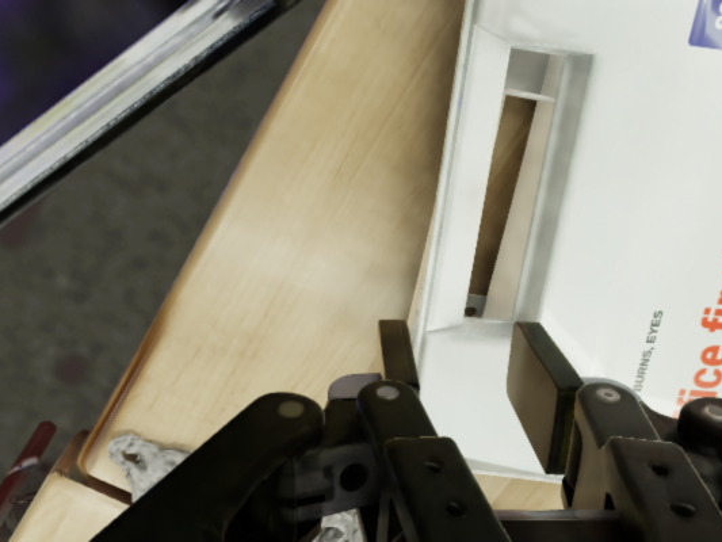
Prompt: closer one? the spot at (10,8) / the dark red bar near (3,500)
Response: The spot at (10,8).

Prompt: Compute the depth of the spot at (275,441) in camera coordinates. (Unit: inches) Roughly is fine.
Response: 4 in.

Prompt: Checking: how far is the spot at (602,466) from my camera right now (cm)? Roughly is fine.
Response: 10 cm.

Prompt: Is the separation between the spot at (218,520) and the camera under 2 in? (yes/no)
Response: No.

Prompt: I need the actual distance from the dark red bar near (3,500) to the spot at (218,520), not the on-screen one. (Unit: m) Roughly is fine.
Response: 1.25 m.

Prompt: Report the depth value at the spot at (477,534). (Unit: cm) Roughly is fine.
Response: 8 cm.

